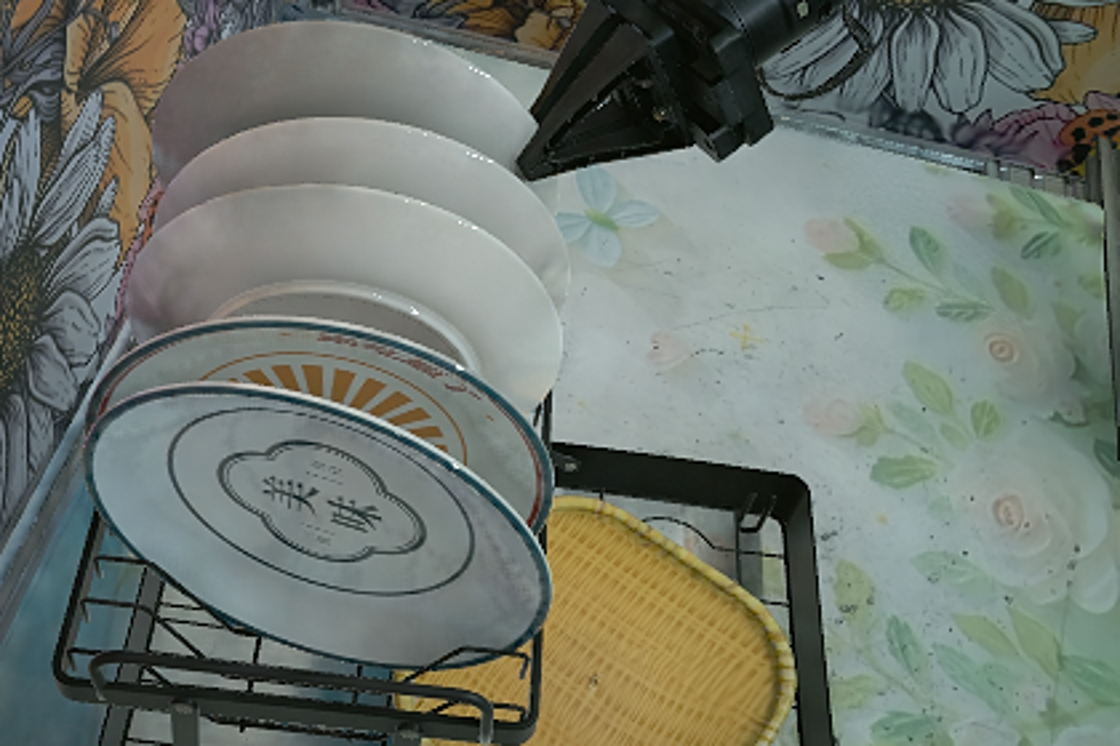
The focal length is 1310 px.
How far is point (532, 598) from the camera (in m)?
0.523
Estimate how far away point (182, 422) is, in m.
0.516
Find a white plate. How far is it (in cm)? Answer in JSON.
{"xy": [372, 502], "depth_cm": 53.1}
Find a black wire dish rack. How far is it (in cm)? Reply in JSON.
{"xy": [321, 715], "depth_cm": 54.4}
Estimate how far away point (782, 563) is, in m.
0.886
